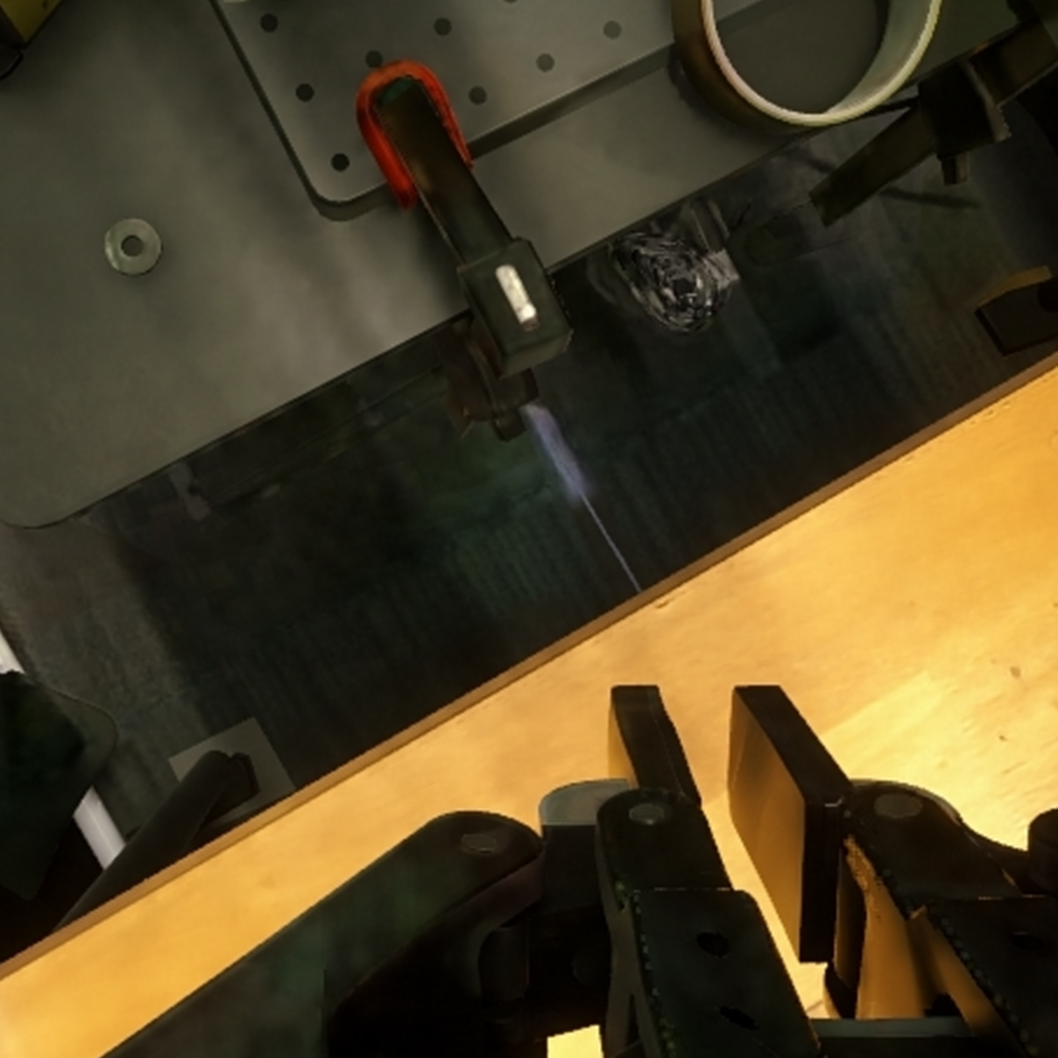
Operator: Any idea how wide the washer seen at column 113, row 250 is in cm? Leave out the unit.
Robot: 1.9
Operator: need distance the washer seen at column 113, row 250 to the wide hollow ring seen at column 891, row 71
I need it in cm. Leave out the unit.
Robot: 26.5
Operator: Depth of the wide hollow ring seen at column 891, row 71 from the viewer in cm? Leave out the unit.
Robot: 36.6
